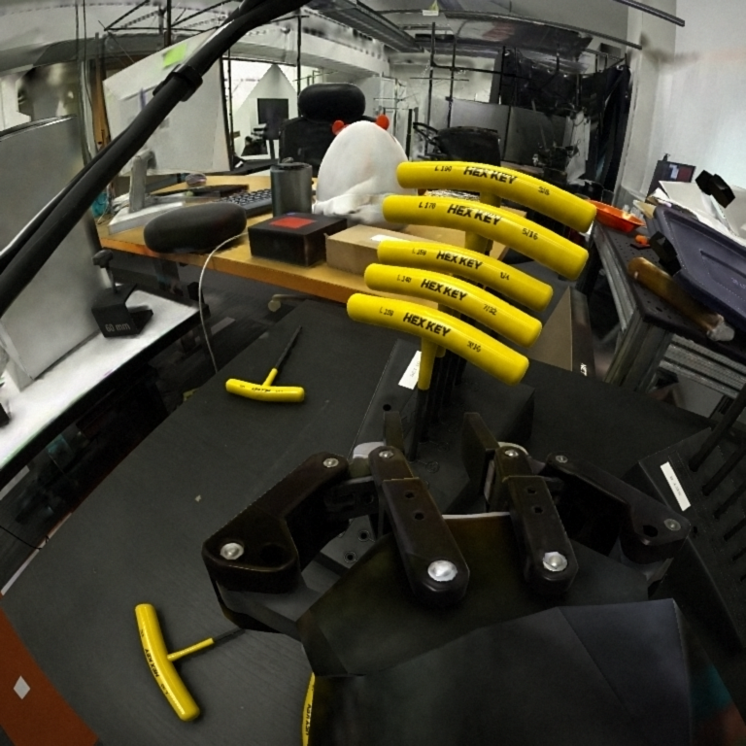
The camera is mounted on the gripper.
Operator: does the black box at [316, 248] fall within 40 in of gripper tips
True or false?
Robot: true
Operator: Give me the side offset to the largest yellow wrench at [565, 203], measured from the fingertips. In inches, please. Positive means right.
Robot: 3.2
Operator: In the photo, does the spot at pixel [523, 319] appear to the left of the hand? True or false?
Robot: false
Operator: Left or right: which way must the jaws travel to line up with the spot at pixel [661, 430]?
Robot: right
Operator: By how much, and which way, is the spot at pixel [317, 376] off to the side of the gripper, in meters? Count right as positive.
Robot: -0.082
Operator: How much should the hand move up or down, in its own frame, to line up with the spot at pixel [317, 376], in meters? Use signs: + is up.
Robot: -0.036
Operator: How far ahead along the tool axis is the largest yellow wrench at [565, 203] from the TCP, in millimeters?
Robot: 39
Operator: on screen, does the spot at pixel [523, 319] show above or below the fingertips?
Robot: above
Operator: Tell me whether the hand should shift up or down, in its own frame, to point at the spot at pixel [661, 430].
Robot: down
